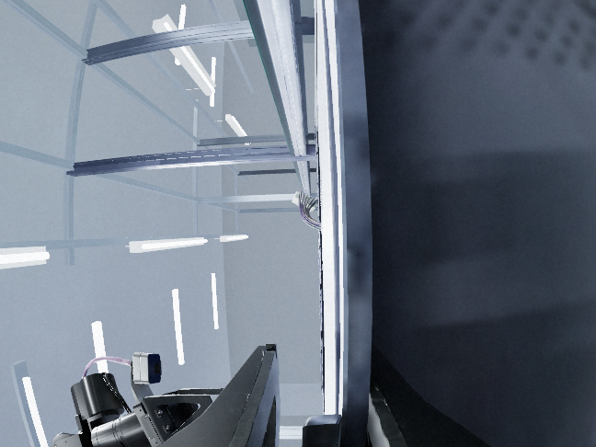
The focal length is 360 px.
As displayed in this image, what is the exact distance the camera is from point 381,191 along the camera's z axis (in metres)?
0.103

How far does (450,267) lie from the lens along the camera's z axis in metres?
0.101

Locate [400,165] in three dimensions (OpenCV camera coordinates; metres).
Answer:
(0.031, -0.017, 0.103)

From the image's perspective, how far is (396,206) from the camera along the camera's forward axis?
0.336ft

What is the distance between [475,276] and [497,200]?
2.5 cm

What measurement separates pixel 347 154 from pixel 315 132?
0.412 m

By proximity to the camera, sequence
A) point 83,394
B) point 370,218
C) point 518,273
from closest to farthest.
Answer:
point 370,218, point 518,273, point 83,394

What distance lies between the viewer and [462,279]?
10.1 cm

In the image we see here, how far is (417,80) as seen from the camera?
10.3 cm

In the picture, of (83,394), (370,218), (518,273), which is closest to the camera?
(370,218)

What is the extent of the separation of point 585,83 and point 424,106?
7.5 cm

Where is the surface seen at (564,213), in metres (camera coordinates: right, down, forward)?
(0.092, -0.003, 0.100)

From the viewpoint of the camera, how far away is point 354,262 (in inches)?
2.42

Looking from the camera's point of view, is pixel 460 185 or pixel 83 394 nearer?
pixel 460 185

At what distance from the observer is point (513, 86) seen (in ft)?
0.332

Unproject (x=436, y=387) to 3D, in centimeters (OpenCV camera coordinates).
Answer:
(4.4, 5.3, 10.1)

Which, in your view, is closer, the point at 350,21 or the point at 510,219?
the point at 350,21

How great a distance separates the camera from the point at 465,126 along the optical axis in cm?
10.2

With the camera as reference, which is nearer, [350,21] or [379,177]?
[350,21]

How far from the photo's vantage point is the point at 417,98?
10.3 centimetres

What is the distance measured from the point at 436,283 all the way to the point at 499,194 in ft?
0.116

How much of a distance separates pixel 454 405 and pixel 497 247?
0.177 ft

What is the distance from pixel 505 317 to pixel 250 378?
83 mm
